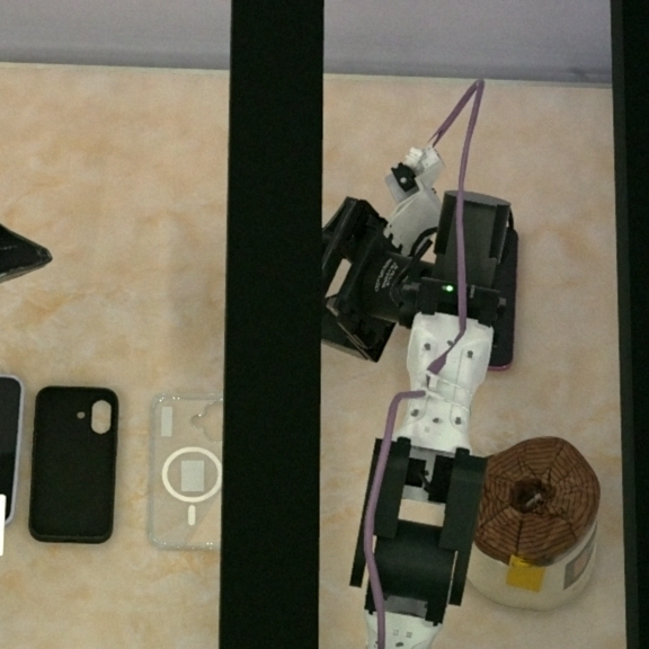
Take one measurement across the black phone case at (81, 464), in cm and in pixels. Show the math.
Physical span ≈ 7.5 cm
Edge pixels: (31, 462), (115, 466)
Span in pixels = √((115 − 31)² + (466 − 462)²) = 84 px
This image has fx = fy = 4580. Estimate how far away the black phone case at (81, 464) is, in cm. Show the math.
Distance from the camera = focal length × physical span / span in pixels = 4580 × 7.5 / 84 = 408.9 cm
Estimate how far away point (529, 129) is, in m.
4.264
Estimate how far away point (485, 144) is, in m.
4.256
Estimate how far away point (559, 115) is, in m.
4.271
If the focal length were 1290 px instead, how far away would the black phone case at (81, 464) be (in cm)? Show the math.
Distance from the camera = focal length × physical span / span in pixels = 1290 × 7.5 / 84 = 115.2 cm
